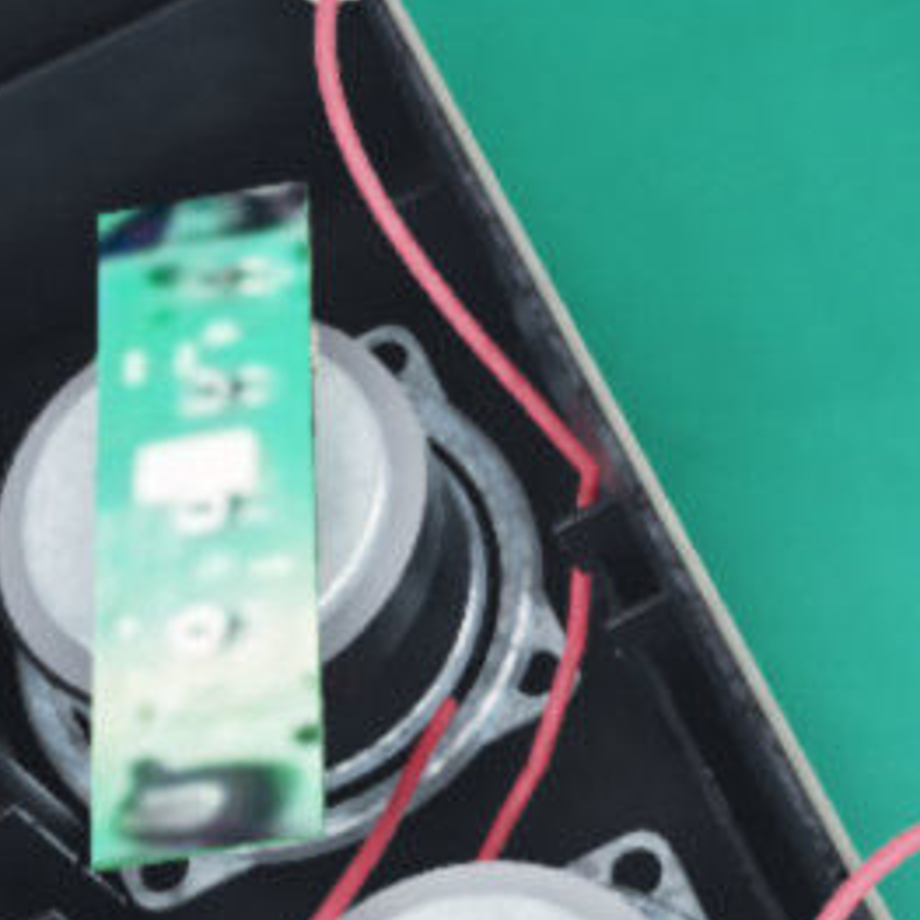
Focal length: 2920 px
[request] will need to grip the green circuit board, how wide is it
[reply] Best guess: 2.7 cm.
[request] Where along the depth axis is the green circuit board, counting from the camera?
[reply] Roughly 32.8 cm from the viewpoint.
